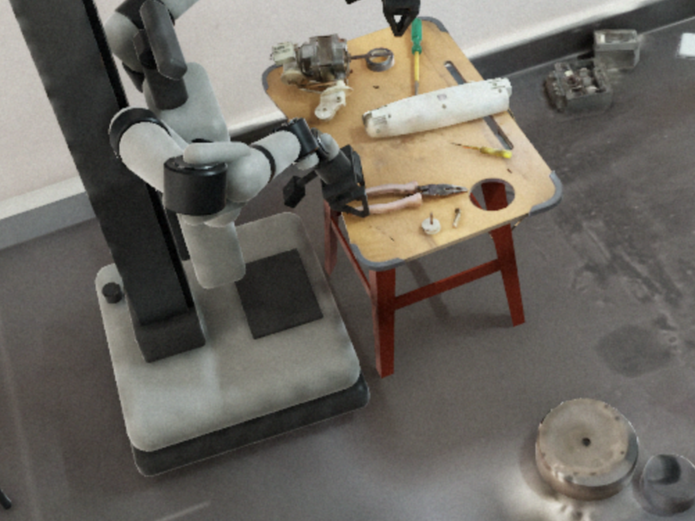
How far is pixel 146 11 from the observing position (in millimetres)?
1809

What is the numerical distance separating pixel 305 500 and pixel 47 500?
53.1cm

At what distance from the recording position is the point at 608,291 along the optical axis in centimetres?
247.5

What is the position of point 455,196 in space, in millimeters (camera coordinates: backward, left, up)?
(-2007, -194, 115)

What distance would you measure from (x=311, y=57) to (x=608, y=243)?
0.850m

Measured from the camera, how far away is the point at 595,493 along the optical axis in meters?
2.133

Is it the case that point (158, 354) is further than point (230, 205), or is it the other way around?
point (158, 354)

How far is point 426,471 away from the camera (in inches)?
87.92

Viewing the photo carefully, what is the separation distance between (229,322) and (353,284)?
379 millimetres

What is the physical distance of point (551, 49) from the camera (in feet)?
9.636

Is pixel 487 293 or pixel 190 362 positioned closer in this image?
pixel 190 362

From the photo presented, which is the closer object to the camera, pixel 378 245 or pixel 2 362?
pixel 378 245

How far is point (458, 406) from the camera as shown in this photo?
2323 mm

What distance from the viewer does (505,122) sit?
6.939 feet

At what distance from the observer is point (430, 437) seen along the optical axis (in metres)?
2.283

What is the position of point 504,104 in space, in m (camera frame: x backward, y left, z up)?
(-2.110, -0.295, 0.294)

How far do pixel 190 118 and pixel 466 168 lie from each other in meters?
0.523
